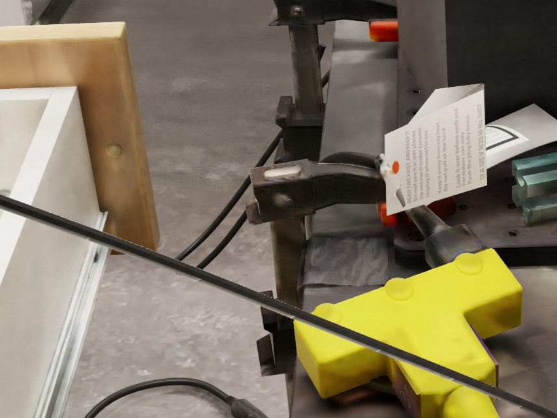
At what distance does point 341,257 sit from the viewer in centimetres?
84.8

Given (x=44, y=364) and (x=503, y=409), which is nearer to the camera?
(x=503, y=409)

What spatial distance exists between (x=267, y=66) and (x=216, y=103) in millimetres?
133

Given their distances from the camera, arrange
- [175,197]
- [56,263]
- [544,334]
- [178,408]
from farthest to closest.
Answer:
[175,197] → [178,408] → [56,263] → [544,334]

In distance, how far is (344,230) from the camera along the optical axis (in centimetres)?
87.1

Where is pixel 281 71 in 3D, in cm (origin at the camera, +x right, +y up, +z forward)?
(0.5, 22.2, 256.2)

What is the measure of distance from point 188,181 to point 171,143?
11.6 cm

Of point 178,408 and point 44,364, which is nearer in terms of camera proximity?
point 44,364

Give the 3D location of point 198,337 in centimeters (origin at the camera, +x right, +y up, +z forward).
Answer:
(-10.2, -16.3, 200.7)

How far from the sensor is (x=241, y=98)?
250.0cm

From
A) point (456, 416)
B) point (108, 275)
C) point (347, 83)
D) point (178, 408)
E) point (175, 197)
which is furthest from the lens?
point (175, 197)

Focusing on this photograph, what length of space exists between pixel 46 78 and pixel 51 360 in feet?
0.55

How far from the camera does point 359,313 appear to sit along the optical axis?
2.452 feet

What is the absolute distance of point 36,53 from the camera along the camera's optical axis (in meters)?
0.89

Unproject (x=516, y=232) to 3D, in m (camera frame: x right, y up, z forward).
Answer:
(0.126, -0.013, 0.835)

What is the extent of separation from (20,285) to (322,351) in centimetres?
15.6

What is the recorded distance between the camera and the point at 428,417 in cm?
72.1

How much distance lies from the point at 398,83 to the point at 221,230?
1.24 metres

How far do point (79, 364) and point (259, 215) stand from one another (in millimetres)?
1181

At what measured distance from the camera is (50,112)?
875mm

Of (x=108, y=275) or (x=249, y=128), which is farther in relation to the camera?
(x=249, y=128)

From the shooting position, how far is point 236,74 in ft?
8.43

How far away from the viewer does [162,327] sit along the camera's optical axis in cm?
203.1
